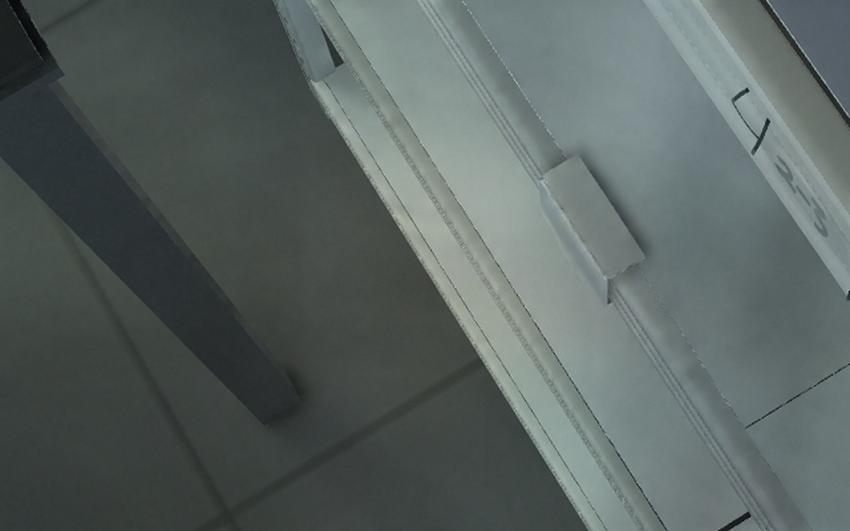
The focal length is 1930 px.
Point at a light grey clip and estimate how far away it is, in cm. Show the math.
Pixel: (585, 226)
Edge pixels: (549, 171), (617, 274)
Size in the image = √((617 - 549)² + (274 - 171)²) = 123 px
Actual size ≈ 6.0 cm
Distance = focal length · actual size / size in the image = 1930 · 6.0 / 123 = 94.1 cm
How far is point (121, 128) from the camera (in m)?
2.332
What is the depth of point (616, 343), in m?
1.514
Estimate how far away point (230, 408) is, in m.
2.236
